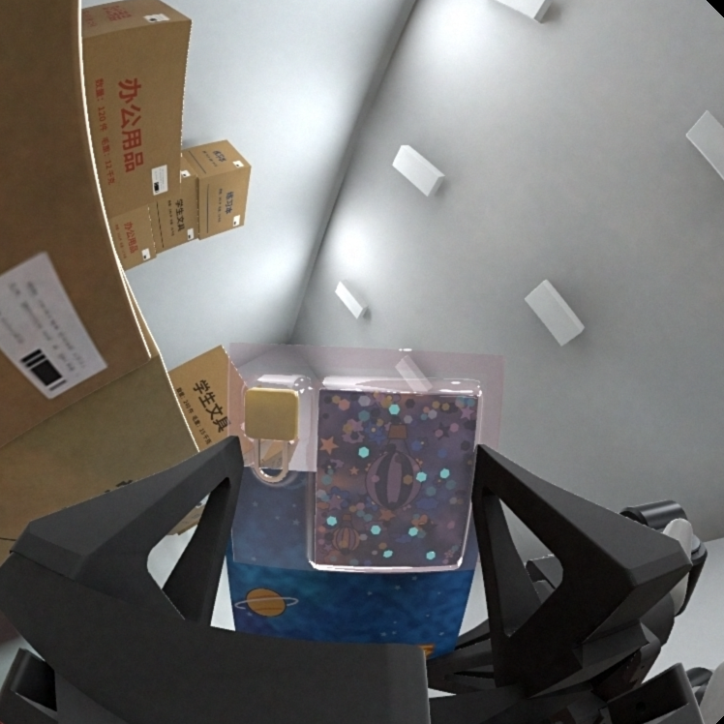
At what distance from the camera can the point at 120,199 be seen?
0.73 metres

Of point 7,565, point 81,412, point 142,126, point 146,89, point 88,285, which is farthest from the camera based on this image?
point 142,126

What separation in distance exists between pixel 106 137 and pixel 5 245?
0.80m

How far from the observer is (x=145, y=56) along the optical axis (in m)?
0.44

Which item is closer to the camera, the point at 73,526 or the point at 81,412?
the point at 73,526

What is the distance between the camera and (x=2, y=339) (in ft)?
0.35

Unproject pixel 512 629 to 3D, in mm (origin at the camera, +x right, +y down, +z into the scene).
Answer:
(43, 74, 73)

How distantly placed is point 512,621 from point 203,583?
8.8 cm

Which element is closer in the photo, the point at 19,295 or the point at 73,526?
the point at 73,526

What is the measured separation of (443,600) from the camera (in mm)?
121

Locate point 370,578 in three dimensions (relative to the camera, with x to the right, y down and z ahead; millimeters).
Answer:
(4, 84, 120)

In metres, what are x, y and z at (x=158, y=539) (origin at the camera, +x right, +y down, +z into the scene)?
(-0.042, 0.037, 0.059)

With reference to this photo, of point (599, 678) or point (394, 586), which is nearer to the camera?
point (599, 678)

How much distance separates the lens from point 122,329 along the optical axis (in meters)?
0.17

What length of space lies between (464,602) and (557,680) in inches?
3.34

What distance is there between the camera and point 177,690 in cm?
2.5

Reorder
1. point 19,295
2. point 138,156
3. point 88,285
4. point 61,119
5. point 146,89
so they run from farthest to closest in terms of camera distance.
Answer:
point 138,156 → point 146,89 → point 88,285 → point 19,295 → point 61,119

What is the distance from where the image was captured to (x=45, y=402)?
159mm

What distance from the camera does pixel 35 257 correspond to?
0.321 ft

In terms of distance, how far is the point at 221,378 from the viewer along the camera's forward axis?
119.9 cm

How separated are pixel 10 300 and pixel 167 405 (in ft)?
0.69

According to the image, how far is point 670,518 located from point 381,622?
0.26 m

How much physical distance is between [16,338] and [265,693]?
18.8 centimetres
